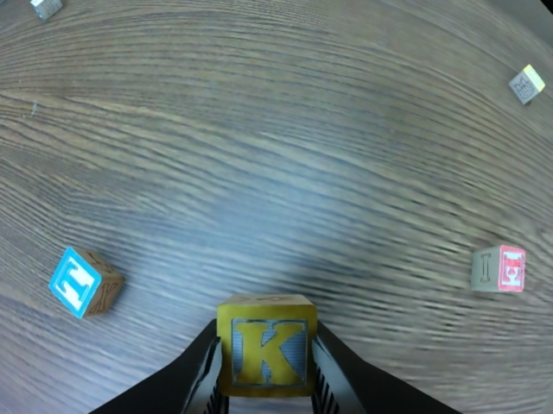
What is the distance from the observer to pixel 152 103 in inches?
7.27

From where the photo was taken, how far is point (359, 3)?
22.9 cm

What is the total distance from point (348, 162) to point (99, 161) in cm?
17.4

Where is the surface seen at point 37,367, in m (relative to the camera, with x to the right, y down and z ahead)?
(-0.177, 0.119, 0.131)

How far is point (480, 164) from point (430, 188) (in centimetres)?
6.5

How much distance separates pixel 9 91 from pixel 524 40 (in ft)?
2.255

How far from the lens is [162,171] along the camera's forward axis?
173 millimetres

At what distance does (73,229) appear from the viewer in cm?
15.9

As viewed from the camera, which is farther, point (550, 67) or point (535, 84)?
point (550, 67)

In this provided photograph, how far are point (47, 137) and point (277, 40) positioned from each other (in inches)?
8.25

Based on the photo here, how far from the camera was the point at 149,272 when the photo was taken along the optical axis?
0.157 metres

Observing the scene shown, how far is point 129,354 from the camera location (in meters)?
0.143

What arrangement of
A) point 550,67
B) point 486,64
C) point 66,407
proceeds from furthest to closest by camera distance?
point 550,67
point 486,64
point 66,407

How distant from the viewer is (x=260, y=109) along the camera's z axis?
18.8cm

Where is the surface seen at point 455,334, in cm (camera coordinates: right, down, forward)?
(12.6, 9.0, 15.7)

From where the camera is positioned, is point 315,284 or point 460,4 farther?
point 460,4

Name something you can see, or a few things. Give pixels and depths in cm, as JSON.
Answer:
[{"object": "yellow letter cube", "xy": [277, 356], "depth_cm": 7.4}, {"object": "blue topped letter cube", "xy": [80, 285], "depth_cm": 12.3}]

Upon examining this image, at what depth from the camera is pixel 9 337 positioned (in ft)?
0.435
